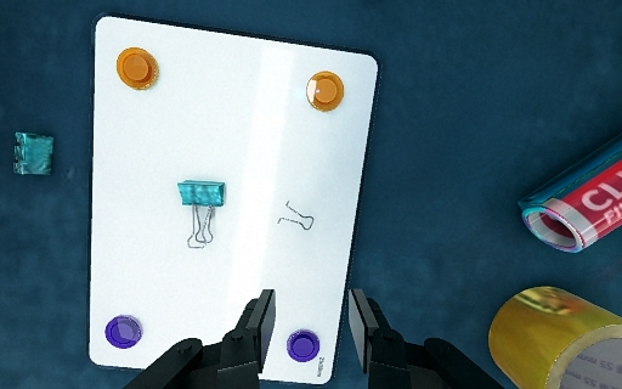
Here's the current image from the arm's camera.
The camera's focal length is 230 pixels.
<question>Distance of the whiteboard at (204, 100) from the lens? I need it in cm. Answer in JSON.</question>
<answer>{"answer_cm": 18.9}</answer>
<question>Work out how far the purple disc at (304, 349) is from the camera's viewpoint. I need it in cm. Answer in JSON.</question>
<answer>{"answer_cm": 21.0}</answer>
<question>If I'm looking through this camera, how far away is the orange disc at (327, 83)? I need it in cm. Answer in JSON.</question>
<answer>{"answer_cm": 18.4}</answer>
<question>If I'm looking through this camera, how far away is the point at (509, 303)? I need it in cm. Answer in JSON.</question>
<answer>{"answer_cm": 22.0}</answer>
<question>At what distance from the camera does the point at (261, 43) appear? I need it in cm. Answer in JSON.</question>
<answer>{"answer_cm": 18.5}</answer>
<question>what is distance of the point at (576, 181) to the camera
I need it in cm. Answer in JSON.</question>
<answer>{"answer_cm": 18.7}</answer>
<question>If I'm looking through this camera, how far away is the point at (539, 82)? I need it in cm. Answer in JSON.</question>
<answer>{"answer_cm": 20.0}</answer>
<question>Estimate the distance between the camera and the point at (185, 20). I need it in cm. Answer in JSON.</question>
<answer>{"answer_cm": 18.7}</answer>
